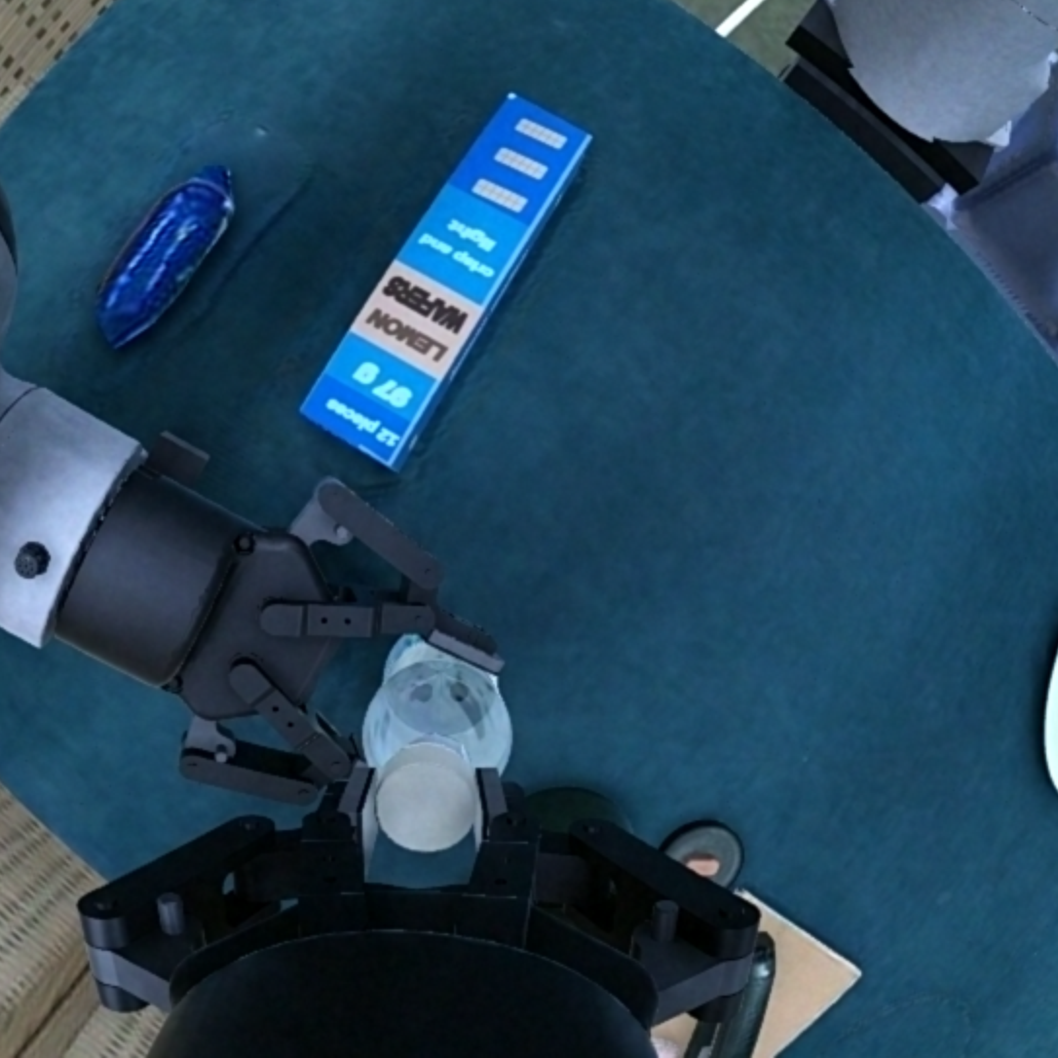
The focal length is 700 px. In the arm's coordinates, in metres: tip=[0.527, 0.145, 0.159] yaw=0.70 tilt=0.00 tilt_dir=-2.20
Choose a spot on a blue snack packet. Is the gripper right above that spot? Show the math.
Blue snack packet: at (160, 264)
Where the gripper would land: (435, 668)
Gap right in the picture ≈ -0.154 m
Gap up in the picture ≈ 0.225 m
Picture right, in the arm's axes = (cos(yaw), sin(yaw)) = (cos(0.70), sin(0.70)) = (0.765, 0.644)
Picture up, in the arm's axes = (-sin(yaw), cos(yaw)) = (-0.644, 0.765)
Move = gap right × picture right + gap up × picture up = -0.154 × (0.765, 0.644) + 0.225 × (-0.644, 0.765) = (-0.263, 0.073) m
Goal = tip + move = (0.527, 0.145) + (-0.263, 0.073) = (0.264, 0.218) m
Distance to move = √((-0.263)² + 0.073²) = 0.273 m
Lined up (within 0.02 m)? 0.273 ≥ 0.02, so no
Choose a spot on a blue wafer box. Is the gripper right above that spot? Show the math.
Blue wafer box: at (529, 168)
Where the gripper would land: (435, 668)
Gap right in the picture ≈ 0.049 m
Gap up in the picture ≈ 0.265 m
Picture right, in the arm's axes = (cos(yaw), sin(yaw)) = (cos(0.70), sin(0.70)) = (0.765, 0.644)
Picture up, in the arm's axes = (-sin(yaw), cos(yaw)) = (-0.644, 0.765)
Move = gap right × picture right + gap up × picture up = 0.049 × (0.765, 0.644) + 0.265 × (-0.644, 0.765) = (-0.133, 0.234) m
Goal = tip + move = (0.527, 0.145) + (-0.133, 0.234) = (0.394, 0.379) m
Distance to move = √((-0.133)² + 0.234²) = 0.269 m
Lined up (within 0.02 m)? 0.269 ≥ 0.02, so no
